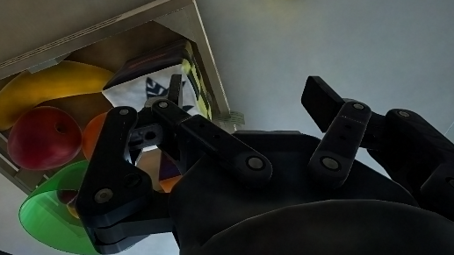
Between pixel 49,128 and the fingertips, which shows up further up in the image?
the fingertips
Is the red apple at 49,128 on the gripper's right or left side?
left
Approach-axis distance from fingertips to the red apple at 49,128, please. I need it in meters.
0.043 meters
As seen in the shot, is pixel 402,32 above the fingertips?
yes
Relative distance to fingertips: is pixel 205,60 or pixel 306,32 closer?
pixel 205,60
